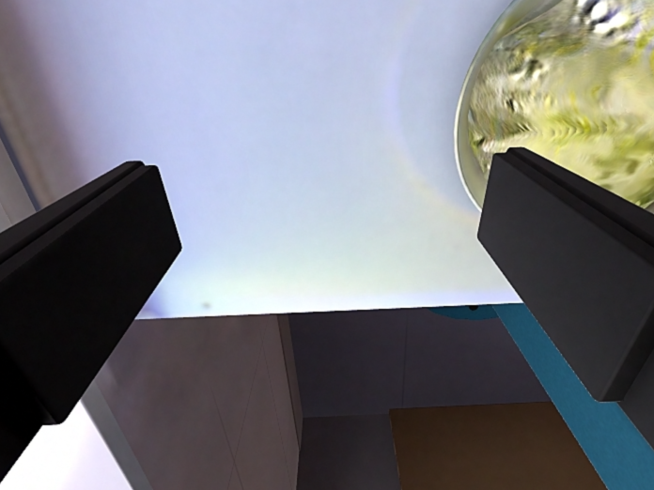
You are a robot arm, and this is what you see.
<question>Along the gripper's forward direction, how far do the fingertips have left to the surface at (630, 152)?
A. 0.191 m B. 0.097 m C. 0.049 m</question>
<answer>B</answer>
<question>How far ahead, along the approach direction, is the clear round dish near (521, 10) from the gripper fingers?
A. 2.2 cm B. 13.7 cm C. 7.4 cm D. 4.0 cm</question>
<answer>B</answer>
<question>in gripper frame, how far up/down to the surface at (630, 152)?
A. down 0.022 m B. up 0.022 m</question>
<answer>A</answer>
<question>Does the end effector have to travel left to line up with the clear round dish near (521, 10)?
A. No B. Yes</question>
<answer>A</answer>
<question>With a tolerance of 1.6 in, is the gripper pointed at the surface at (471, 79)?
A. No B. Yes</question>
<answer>A</answer>
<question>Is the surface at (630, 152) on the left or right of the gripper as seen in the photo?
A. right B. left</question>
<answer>A</answer>
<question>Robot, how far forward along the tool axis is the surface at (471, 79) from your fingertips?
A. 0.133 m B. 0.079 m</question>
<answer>A</answer>
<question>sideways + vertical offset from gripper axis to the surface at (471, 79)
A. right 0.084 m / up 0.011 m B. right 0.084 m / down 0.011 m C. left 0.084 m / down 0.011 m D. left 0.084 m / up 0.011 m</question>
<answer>A</answer>
